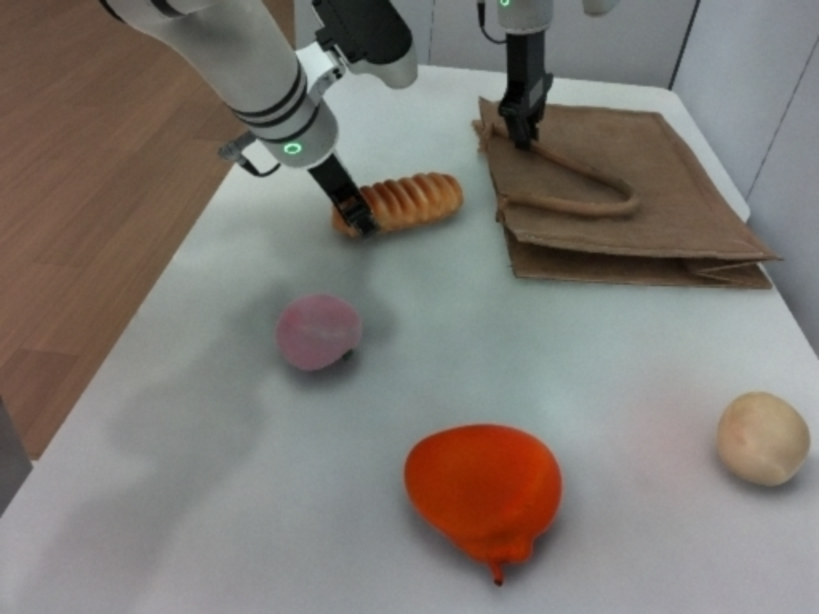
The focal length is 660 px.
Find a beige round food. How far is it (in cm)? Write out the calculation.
Pixel: (747, 442)
Opposite edges: (743, 477), (782, 399)
Apparent size = √((782 − 743)² + (477 − 399)²) = 87 px
Actual size ≈ 6.0 cm
Distance from the camera = focal length × actual size ÷ apparent size = 660 × 6.0 ÷ 87 = 45.5 cm
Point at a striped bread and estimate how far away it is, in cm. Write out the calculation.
Pixel: (418, 191)
Opposite edges: (408, 177), (418, 225)
Apparent size = √((418 − 408)² + (225 − 177)²) = 49 px
Actual size ≈ 5.1 cm
Distance from the camera = focal length × actual size ÷ apparent size = 660 × 5.1 ÷ 49 = 68.7 cm
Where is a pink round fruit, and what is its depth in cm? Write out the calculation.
Pixel: (306, 326)
Opposite edges: (275, 331), (361, 331)
Apparent size = 361 − 275 = 86 px
Actual size ≈ 6.4 cm
Distance from the camera = focal length × actual size ÷ apparent size = 660 × 6.4 ÷ 86 = 49.1 cm
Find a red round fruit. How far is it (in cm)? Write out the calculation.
Pixel: (498, 501)
Opposite edges: (432, 435), (541, 533)
Apparent size = √((541 − 432)² + (533 − 435)²) = 147 px
Actual size ≈ 8.6 cm
Distance from the camera = focal length × actual size ÷ apparent size = 660 × 8.6 ÷ 147 = 38.6 cm
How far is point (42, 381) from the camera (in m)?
1.47
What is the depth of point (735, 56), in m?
0.86
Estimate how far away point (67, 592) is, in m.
0.36
